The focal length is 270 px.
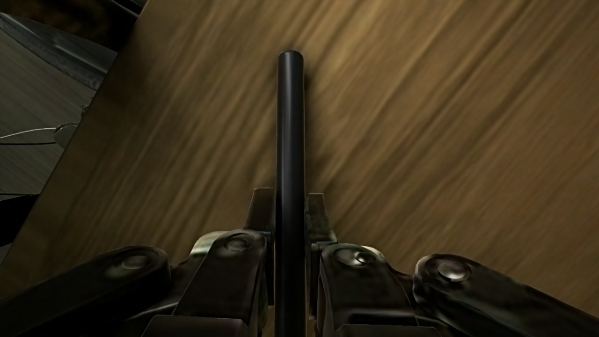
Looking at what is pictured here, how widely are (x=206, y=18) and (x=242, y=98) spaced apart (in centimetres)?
3.8

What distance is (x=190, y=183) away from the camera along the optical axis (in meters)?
0.130

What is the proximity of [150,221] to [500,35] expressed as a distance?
0.180m

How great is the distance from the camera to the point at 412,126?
0.394 ft

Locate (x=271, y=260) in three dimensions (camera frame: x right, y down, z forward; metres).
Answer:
(-0.007, 0.023, 0.067)

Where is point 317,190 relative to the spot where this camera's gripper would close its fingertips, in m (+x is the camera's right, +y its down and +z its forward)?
(0.012, -0.008, 0.026)

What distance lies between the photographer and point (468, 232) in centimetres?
12.5

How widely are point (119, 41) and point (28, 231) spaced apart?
0.109 meters

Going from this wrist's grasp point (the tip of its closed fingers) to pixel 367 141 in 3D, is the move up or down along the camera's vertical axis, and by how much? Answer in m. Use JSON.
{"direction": "up", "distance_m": 0.031}

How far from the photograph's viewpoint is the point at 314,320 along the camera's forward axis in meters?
0.136

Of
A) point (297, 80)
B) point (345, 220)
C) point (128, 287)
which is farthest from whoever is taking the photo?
point (345, 220)

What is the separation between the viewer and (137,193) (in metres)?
0.133

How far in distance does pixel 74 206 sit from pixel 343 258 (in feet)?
0.485

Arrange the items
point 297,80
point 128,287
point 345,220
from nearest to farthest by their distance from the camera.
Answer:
1. point 128,287
2. point 297,80
3. point 345,220

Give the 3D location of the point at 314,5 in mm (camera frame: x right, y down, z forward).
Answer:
(6, -70, 116)

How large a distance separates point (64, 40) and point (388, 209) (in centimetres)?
33.6

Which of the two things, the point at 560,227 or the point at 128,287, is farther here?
the point at 560,227

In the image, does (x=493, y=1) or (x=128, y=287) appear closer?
(x=128, y=287)

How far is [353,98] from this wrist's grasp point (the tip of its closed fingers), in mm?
60

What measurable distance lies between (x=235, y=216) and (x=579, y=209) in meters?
0.157

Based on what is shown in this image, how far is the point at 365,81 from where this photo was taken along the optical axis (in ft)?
0.390

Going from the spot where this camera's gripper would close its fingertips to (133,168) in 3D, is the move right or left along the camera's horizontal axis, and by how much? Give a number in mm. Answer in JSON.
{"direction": "left", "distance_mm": 78}

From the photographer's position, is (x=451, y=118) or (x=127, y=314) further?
(x=451, y=118)

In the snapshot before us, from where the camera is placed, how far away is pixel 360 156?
0.123 meters

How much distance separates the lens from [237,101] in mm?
124

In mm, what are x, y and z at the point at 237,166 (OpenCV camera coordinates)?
(-29, -1, 128)

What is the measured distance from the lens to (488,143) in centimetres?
11.9
